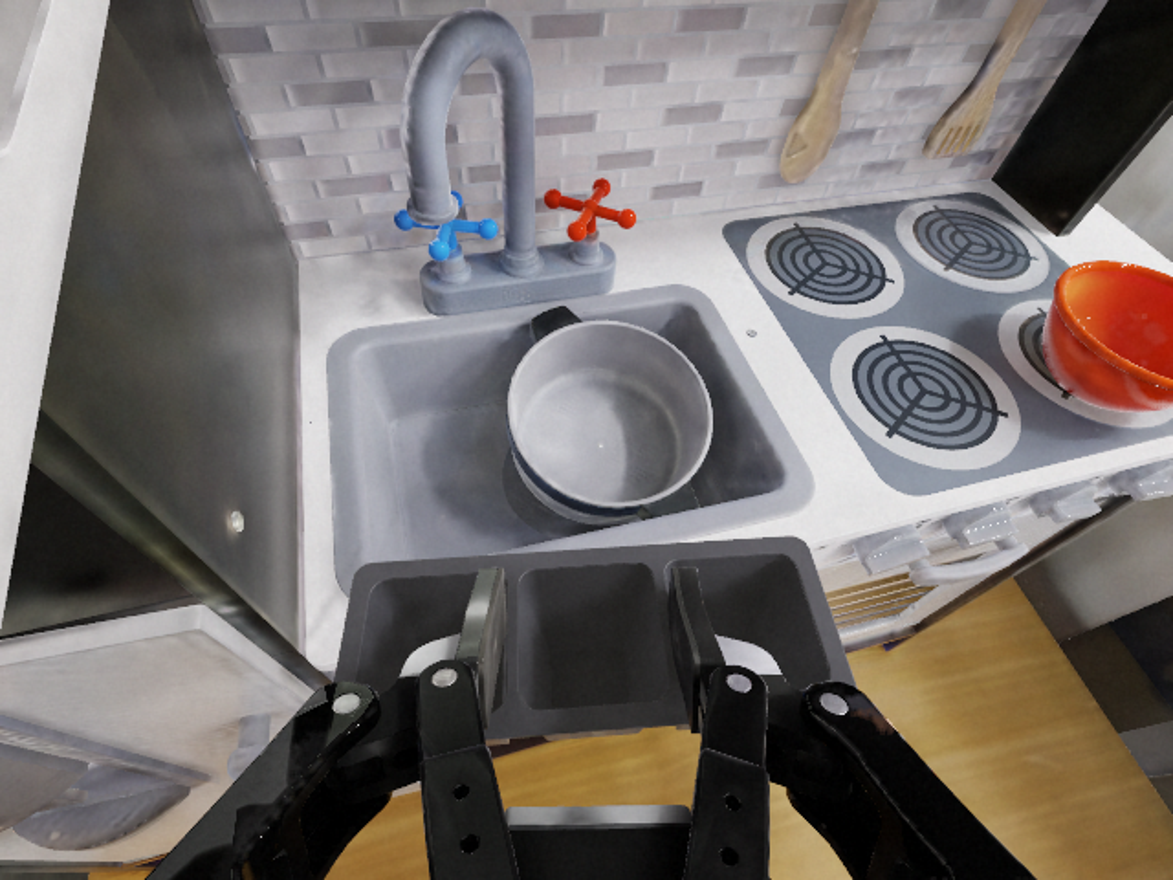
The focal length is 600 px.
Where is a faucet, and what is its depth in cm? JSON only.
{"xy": [435, 59], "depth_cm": 24.6}
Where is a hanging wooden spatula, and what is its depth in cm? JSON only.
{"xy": [963, 138], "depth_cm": 47.8}
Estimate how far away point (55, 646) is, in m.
0.198
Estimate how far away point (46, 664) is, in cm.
20.0
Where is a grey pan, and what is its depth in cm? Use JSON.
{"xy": [570, 439], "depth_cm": 40.9}
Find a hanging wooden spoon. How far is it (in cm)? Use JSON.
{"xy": [840, 63], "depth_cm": 39.7}
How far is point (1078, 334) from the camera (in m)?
0.347
